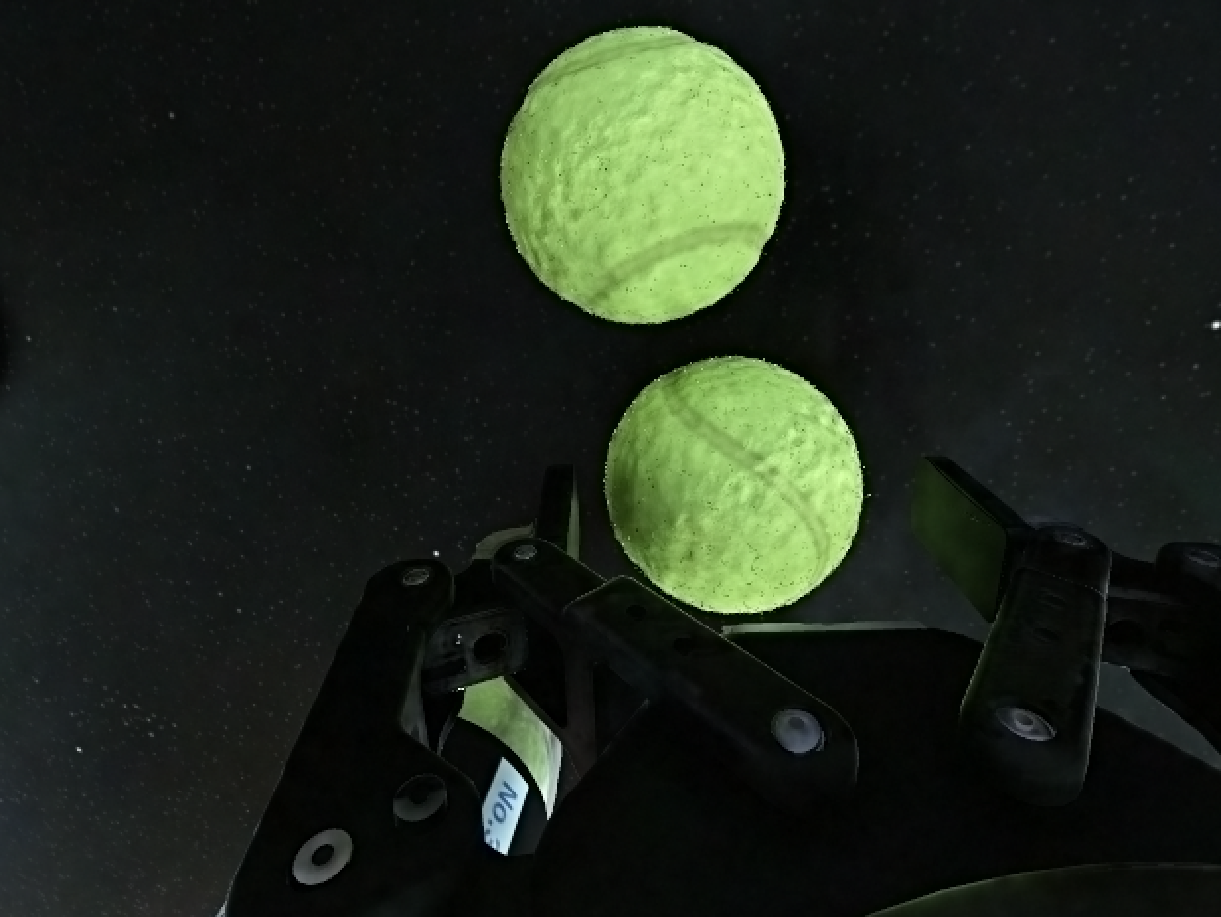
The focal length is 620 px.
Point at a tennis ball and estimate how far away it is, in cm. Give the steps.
Position in the image: (690, 453)
Opposite edges: (662, 376), (805, 592)
Size in the image = sqrt((805 - 662)^2 + (592 - 376)^2) = 259 px
Physical size: about 6.3 cm
Distance from the camera = focal length * physical size / size in the image = 620 * 6.3 / 259 = 15.1 cm
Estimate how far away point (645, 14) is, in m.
0.174
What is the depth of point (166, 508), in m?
0.249
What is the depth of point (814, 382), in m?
0.193
